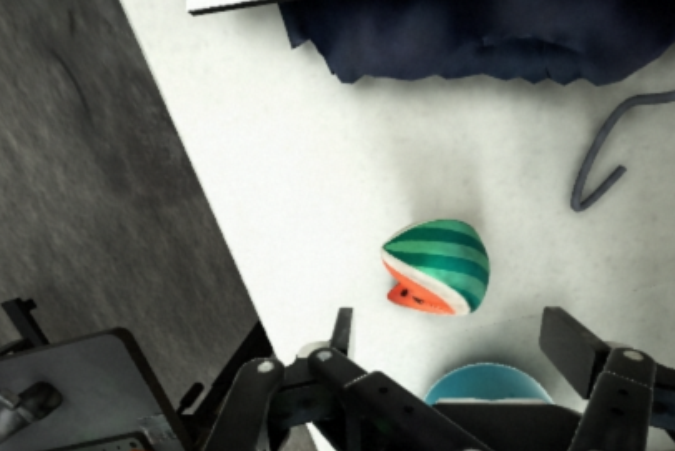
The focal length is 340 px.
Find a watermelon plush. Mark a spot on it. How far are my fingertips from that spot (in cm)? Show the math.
Where the fingertips would meet: pixel (442, 313), depth ≈ 16.9 cm
Watermelon plush: pixel (429, 253), depth ≈ 18.2 cm
Ahead = object depth − fingertip depth = 18.2 − 16.9 = 1.3 cm
Right of the fingertips ≈ -0.3 cm
Down from the fingertips ≈ -3.0 cm
Distance = √(ahead² + right² + down²) = √(1.3² + (-0.3)² + (-3.0)²) = 3.3 cm
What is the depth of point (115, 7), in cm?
98.6
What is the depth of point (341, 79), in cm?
19.8
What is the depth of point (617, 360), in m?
0.105
